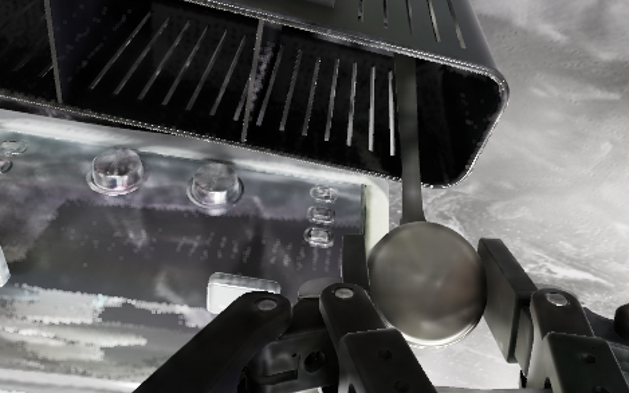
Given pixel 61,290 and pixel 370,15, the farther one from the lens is pixel 61,290.
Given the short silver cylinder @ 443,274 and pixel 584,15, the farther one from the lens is pixel 584,15.
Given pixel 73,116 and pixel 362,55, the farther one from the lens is pixel 73,116.
